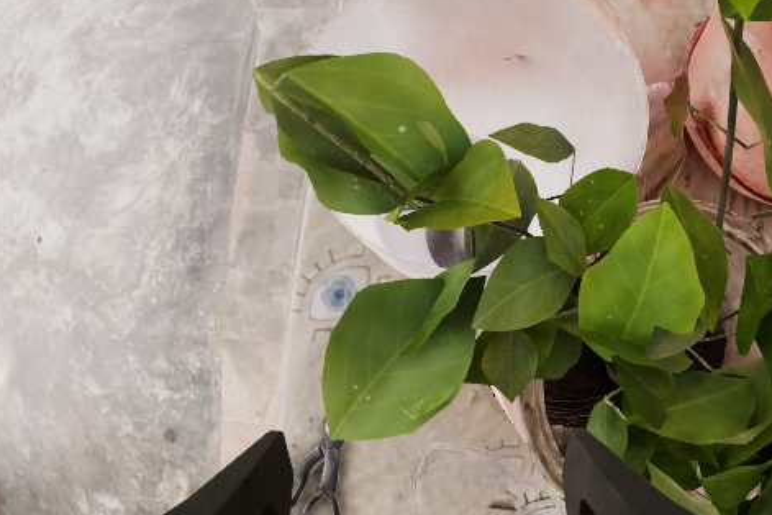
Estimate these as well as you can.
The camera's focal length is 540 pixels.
Q: Relative to my fingertips, how far to the side is the black scissors near column 317, row 458, in centimetres? Number only. Use signs: + is left.
A: 9.3
Q: Measure the gap from the fingertips to point column 536, row 259. Report lengths in centimetres. Number only.
A: 8.0
Q: Tell me which way, left or right, the TCP should go for point column 576, row 209.
A: right
Q: Forward gap along the tool axis between gripper tips and point column 576, row 209, in centimetres? Number only.
A: 8.6
